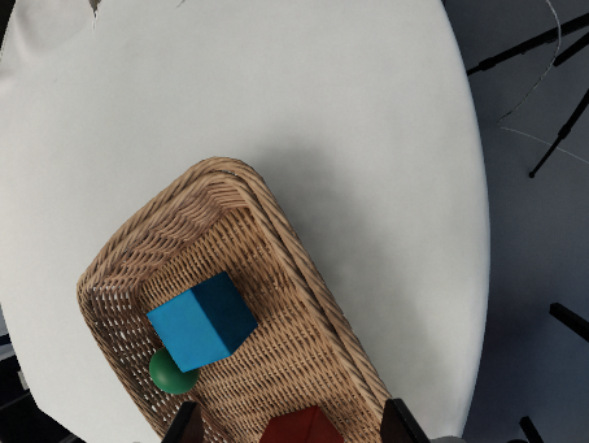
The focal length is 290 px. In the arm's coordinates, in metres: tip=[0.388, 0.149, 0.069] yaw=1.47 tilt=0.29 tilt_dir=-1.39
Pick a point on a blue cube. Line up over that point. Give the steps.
Blue cube: pixel (210, 337)
Spot straight below the gripper: (325, 319)
Offset right in the picture ≈ -0.064 m
Offset up in the picture ≈ 0.003 m
Picture right, in the arm's axes = (cos(yaw), sin(yaw)) = (cos(1.47), sin(1.47)) = (0.101, 0.995)
Picture up, in the arm's axes = (-sin(yaw), cos(yaw)) = (-0.995, 0.101)
Move = offset right · picture right + offset up · picture up = -0.064 · (0.101, 0.995) + 0.003 · (-0.995, 0.101) = (-0.009, -0.063) m
Goal = tip + move = (0.388, 0.149) + (-0.009, -0.063) = (0.379, 0.086) m
Length of the move = √((-0.009)² + (-0.063)²) = 0.064 m
Lined up already (within 0.02 m)? 0.064 ≥ 0.02, so no
